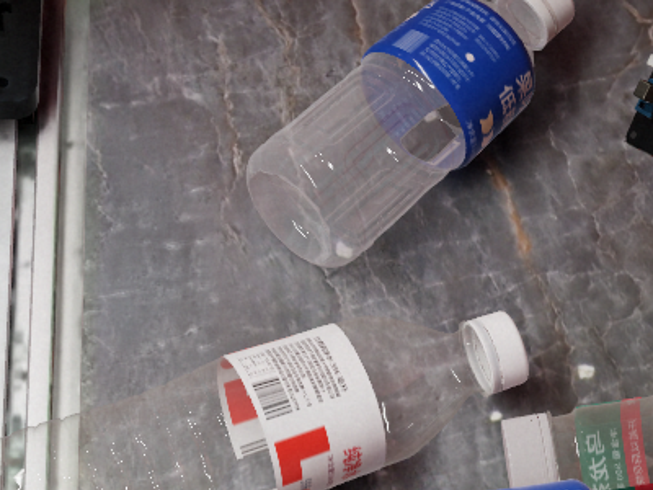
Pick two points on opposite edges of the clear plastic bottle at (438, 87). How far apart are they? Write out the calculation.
Real size: about 14.8 cm
Edge pixels: (274, 235), (531, 5)
Size in the image = sqrt((531 - 274)^2 + (235 - 5)^2) = 345 px
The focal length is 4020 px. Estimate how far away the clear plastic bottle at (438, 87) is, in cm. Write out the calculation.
Distance from the camera = focal length * real size / size in the image = 4020 * 14.8 / 345 = 172.5 cm
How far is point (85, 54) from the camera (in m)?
1.75
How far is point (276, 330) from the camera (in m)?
1.66
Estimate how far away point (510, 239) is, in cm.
169.0
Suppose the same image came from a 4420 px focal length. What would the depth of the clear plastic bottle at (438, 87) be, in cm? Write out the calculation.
Distance from the camera = focal length * real size / size in the image = 4420 * 14.8 / 345 = 189.6 cm
